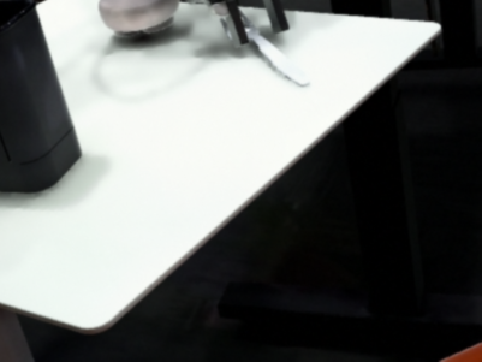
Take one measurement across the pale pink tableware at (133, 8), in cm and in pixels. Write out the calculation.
Actual span: about 7.3 cm
Edge pixels: (99, 15), (180, 0)
Span in pixels = sqrt((180 - 99)^2 + (15 - 0)^2) = 82 px
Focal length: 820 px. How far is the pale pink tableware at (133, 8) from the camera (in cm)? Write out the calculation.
Depth = focal length * actual span / span in pixels = 820 * 7.3 / 82 = 73.0 cm
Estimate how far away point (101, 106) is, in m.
0.626
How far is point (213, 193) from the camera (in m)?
0.485
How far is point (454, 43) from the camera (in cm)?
186.4
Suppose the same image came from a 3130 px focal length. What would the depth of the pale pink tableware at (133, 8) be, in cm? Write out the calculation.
Depth = focal length * actual span / span in pixels = 3130 * 7.3 / 82 = 278.6 cm
